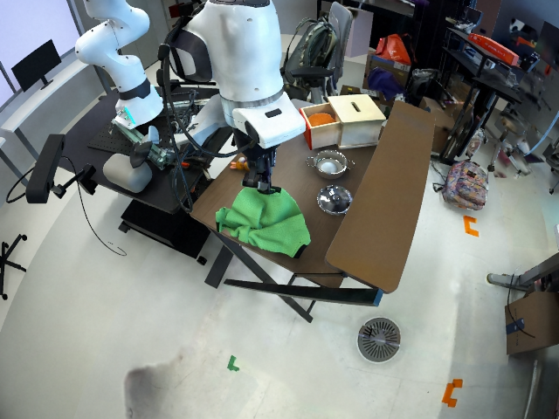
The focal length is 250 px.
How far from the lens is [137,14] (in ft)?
1.64

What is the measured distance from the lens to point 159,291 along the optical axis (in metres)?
1.24

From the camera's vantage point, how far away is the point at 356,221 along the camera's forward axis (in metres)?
0.47

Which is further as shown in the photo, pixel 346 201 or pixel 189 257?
pixel 189 257

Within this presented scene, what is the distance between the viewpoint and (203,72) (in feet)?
0.90

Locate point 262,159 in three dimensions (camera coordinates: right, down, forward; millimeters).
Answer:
(-27, -80, 395)

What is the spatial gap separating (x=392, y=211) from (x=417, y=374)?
1027mm

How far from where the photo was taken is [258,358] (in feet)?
3.41

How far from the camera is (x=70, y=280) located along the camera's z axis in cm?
125.8

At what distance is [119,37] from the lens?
1.671ft

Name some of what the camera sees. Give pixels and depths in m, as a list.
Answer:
- green cloth (265,221): 0.524 m
- wooden box (349,131): 0.718 m
- silver lid (330,197): 0.662 m
- grey rounded block (123,174): 0.618 m
- silver pot (333,167): 0.727 m
- rucksack (308,48): 1.213 m

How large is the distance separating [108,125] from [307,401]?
5.082 feet

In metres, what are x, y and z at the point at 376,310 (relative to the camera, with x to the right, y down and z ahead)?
(0.490, 0.512, 1.138)

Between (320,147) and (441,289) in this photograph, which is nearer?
(320,147)

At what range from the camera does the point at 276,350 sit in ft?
3.48

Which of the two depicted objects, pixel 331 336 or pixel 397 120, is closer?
pixel 397 120

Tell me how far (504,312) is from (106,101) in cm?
266.3

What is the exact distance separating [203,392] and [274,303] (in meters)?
0.59
